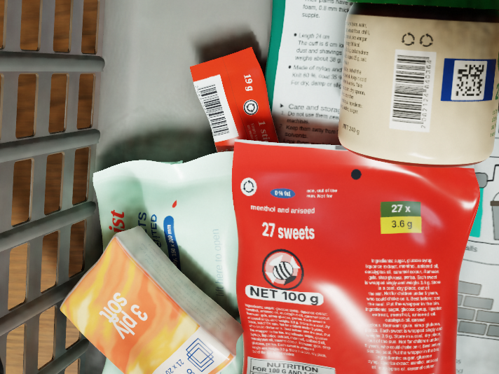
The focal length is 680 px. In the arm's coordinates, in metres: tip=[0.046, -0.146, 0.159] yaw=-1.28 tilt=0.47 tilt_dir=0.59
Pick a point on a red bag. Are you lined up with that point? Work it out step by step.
Red bag: at (350, 233)
Spot straight below the gripper: (360, 172)
Error right in the picture ≈ -0.004 m
Error up in the picture ≈ -0.026 m
Picture right, in the arm's axes = (cos(yaw), sin(yaw)) = (cos(-1.28), sin(-1.28)) = (0.287, -0.958)
Picture up, in the arm's axes = (-sin(yaw), cos(yaw)) = (0.958, 0.287)
Move = error right × picture right + error up × picture up = -0.004 × (0.287, -0.958) + (-0.026) × (0.958, 0.287) = (-0.026, -0.004) m
New position = tip + move = (0.046, -0.146) + (-0.026, -0.004) = (0.020, -0.150) m
Distance to move = √((-0.026)² + (-0.004)²) = 0.026 m
Lined up (within 0.02 m)? 0.026 ≥ 0.02, so no
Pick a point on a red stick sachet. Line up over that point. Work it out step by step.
Red stick sachet: at (234, 111)
Spot straight below the gripper: (360, 172)
Error right in the picture ≈ -0.060 m
Error up in the picture ≈ 0.026 m
Picture right, in the arm's axes = (cos(yaw), sin(yaw)) = (cos(-1.28), sin(-1.28)) = (0.287, -0.958)
Picture up, in the arm's axes = (-sin(yaw), cos(yaw)) = (0.958, 0.287)
Move = error right × picture right + error up × picture up = -0.060 × (0.287, -0.958) + 0.026 × (0.958, 0.287) = (0.008, 0.065) m
New position = tip + move = (0.046, -0.146) + (0.008, 0.065) = (0.054, -0.081) m
Distance to move = √(0.008² + 0.065²) = 0.065 m
Lined up before the move (within 0.02 m)? 0.065 ≥ 0.02, so no
